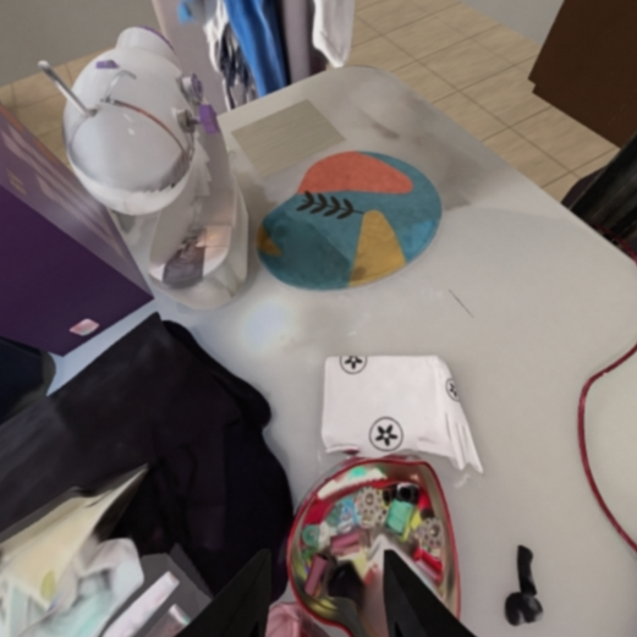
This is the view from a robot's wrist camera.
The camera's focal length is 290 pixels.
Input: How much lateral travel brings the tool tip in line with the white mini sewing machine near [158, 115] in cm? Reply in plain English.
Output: 12.2 centimeters to the left to line up with the white mini sewing machine near [158, 115].
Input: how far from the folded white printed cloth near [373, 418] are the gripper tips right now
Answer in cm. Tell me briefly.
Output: It measures 18.5 centimeters.
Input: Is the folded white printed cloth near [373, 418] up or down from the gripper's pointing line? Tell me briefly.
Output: Shift down.
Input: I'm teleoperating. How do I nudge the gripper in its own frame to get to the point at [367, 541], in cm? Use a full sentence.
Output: Move the gripper 2.9 centimeters to the right, 9.8 centimeters down and 13.0 centimeters forward.
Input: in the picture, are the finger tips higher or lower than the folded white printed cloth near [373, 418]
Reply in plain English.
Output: The finger tips are lower in the picture.
